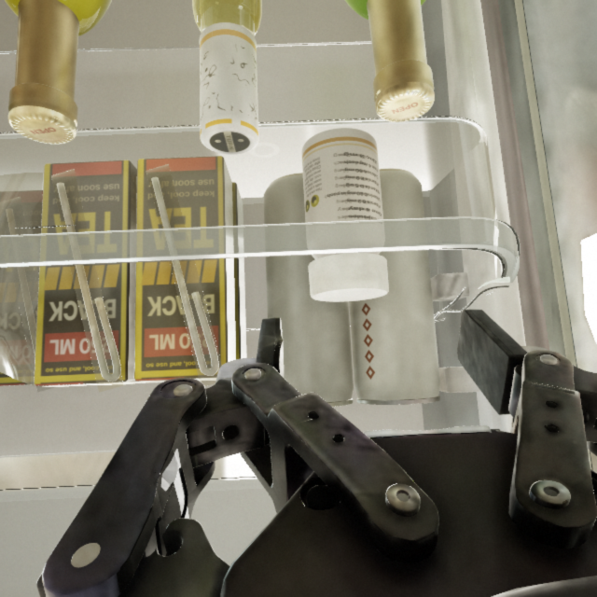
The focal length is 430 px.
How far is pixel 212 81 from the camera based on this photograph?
0.675 feet

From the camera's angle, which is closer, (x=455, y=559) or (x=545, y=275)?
(x=455, y=559)

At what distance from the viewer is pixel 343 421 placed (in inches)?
3.61

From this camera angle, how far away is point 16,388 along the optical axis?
0.329 m

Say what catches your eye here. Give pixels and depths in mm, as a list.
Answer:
- yellow bottle (43,21): 211 mm
- green bottle (398,50): 208 mm
- clear bottle (219,44): 208 mm

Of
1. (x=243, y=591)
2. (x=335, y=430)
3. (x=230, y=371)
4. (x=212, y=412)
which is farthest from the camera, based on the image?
(x=230, y=371)

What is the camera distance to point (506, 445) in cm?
9.3

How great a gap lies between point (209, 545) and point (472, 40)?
31.5cm

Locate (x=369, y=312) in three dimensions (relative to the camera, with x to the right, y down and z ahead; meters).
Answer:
(0.045, 0.009, 0.277)

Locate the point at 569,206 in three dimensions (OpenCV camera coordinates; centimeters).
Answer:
(22.3, -7.6, 35.8)

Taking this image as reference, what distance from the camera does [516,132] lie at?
31.2cm

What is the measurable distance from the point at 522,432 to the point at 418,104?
6.95 inches

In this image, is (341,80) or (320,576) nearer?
(320,576)

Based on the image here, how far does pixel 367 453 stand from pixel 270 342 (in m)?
0.063

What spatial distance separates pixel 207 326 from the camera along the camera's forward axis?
0.242 meters

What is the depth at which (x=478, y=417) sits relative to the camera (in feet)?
0.917

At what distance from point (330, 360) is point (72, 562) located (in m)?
0.209

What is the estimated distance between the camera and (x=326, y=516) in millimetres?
78
